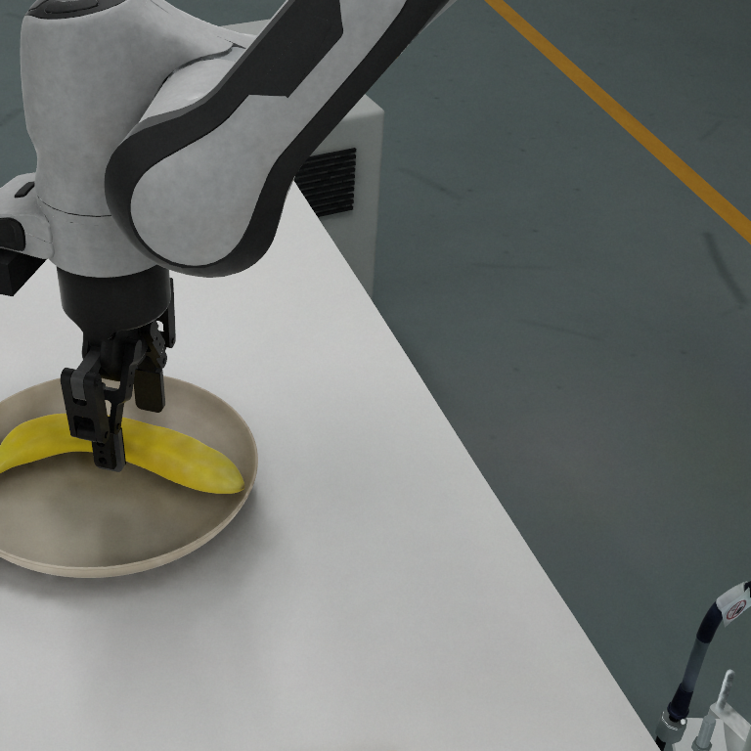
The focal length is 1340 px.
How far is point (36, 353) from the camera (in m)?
1.125
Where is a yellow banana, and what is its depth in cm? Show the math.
Location: (175, 454)
Edges: (172, 480), (189, 436)
Apparent size = sqrt((189 - 172)^2 + (480 - 436)^2) = 47 px
Physical size: about 3.5 cm
Depth = focal length * physical size / apparent size = 1340 * 3.5 / 47 = 99.8 cm
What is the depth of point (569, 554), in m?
2.122
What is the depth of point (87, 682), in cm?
84.7
